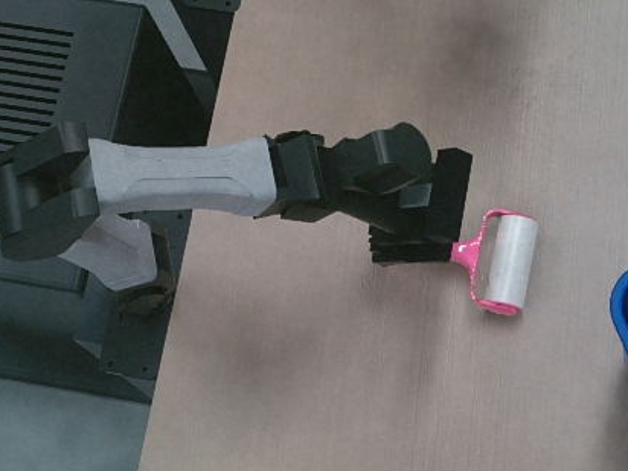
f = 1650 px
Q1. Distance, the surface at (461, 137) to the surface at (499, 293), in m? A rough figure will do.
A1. 0.2

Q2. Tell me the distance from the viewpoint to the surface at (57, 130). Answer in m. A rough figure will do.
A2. 1.5

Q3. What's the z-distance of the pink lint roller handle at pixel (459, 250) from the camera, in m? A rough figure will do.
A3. 1.8

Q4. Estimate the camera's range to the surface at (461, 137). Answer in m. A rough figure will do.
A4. 1.9

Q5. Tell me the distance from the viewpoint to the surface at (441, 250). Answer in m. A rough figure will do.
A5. 1.7

